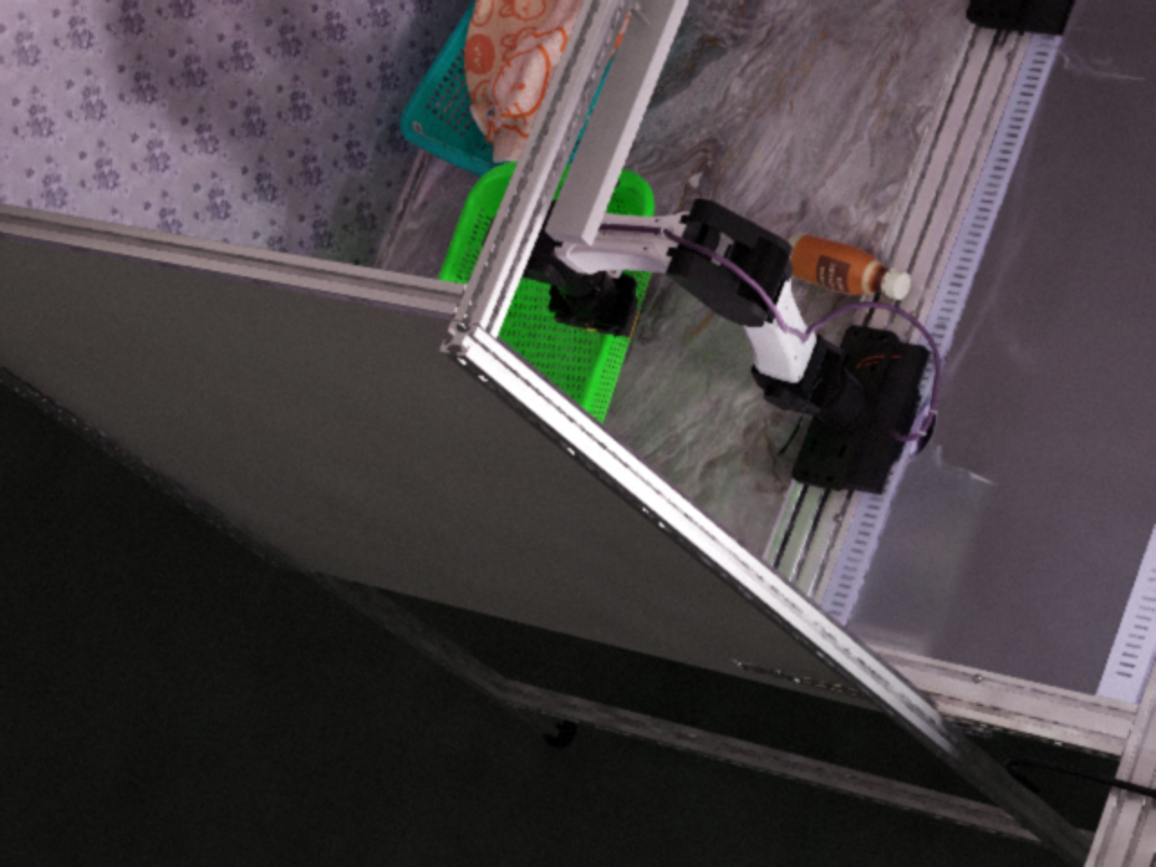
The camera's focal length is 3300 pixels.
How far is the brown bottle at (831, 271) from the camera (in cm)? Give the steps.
Actual size ≈ 5.7 cm
Endpoints: (826, 288), (842, 242)
Apparent size = √((842 − 826)² + (288 − 242)²) = 49 px
Distance = focal length × actual size / apparent size = 3300 × 5.7 / 49 = 383.9 cm
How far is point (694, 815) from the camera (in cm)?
465.2
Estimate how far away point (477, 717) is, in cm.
490.4
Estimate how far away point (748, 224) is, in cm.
347.9
